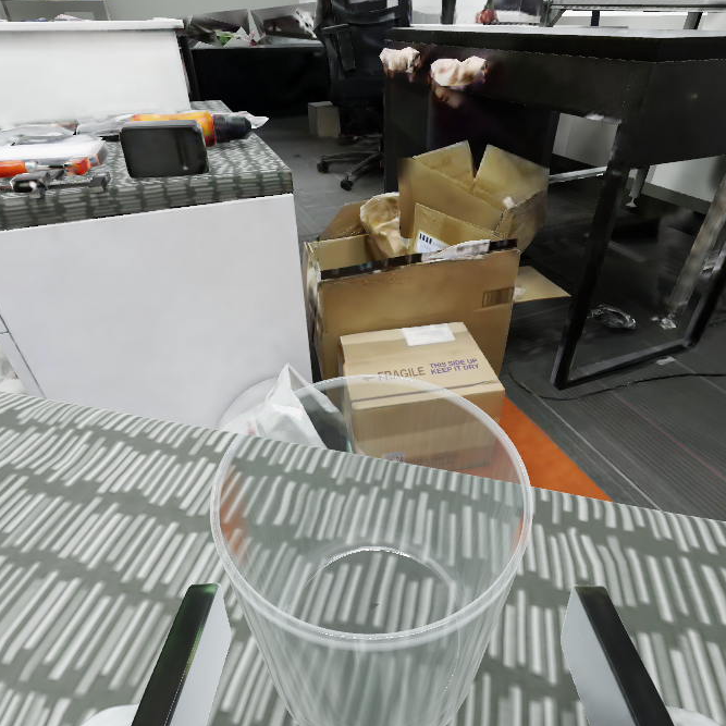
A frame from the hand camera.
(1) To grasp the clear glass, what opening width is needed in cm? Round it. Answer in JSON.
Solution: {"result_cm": 7}
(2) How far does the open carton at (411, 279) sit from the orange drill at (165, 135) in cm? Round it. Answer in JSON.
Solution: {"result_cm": 51}
